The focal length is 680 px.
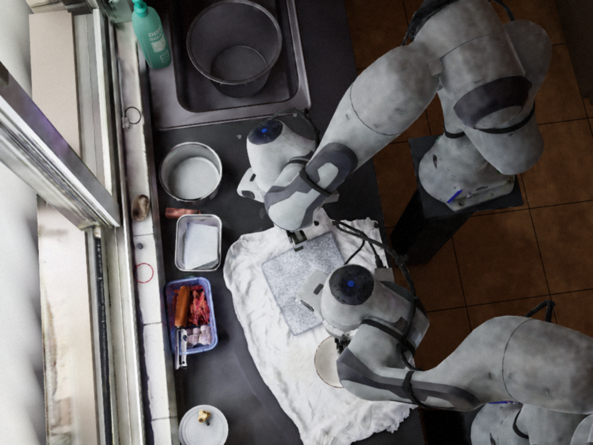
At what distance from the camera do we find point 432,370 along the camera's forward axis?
946 mm

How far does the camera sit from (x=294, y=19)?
67.46 inches

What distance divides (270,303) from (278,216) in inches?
14.69

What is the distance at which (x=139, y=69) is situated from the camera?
1.57 m

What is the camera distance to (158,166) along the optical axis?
63.29 inches

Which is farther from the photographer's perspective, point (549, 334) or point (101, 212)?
point (101, 212)

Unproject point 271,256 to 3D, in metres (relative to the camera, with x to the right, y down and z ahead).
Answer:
(-0.056, 0.077, 1.548)

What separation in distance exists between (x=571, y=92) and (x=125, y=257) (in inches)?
73.70

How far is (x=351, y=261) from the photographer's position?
1.55m

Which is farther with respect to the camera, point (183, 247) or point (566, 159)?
point (566, 159)

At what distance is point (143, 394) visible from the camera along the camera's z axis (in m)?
1.37

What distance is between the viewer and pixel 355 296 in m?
1.04

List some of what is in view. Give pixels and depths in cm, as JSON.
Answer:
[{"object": "round metal container", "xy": [186, 177], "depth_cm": 159.9}, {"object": "white flat board", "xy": [194, 251], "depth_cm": 150.6}, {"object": "large dark gray container", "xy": [215, 36], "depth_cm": 182.4}, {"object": "green soap bottle", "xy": [158, 54], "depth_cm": 160.4}]

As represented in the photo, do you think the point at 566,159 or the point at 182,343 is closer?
the point at 182,343

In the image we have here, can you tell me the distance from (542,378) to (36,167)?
79.1 cm

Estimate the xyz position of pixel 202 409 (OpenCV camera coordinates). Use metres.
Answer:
(-0.189, 0.379, 1.379)

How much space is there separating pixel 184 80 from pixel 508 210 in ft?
4.12

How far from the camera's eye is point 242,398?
57.83 inches
